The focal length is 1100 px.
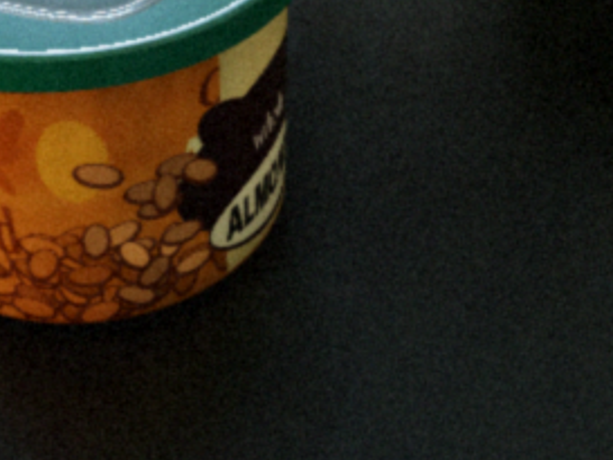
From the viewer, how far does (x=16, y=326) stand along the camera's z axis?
21.2 centimetres

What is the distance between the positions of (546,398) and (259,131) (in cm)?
7.3

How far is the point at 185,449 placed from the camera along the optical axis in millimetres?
193

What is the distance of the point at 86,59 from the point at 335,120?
0.337 feet

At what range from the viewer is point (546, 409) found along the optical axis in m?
0.202

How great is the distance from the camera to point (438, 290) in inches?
8.74

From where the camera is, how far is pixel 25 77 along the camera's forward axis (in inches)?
6.53

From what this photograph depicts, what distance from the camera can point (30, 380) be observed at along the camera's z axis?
0.667 feet

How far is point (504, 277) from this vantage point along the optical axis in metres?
0.225

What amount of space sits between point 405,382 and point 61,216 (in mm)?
70

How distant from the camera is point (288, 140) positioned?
25.4 cm

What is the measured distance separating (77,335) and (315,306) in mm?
47

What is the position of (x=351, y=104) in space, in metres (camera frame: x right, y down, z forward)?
(0.011, -0.030, 0.264)

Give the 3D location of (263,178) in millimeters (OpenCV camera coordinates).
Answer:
(-9, -10, 217)

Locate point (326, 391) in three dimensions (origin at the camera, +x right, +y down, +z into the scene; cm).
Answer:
(0.4, 3.0, 20.3)

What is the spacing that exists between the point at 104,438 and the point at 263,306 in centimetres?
4.3

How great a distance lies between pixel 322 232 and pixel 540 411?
0.198ft

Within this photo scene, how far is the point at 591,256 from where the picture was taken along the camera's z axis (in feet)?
0.754
